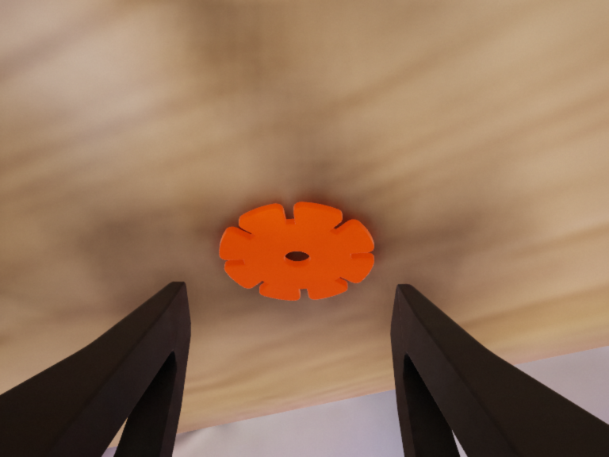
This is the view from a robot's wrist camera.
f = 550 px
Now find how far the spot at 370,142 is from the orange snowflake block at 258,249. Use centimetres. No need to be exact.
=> 3 cm
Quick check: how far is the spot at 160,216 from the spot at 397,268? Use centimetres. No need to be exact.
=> 5 cm
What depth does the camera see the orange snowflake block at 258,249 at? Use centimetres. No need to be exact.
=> 11 cm
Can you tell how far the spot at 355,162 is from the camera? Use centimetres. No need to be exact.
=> 10 cm
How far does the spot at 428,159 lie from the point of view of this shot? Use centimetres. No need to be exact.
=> 10 cm
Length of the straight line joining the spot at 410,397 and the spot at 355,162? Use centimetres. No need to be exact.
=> 5 cm
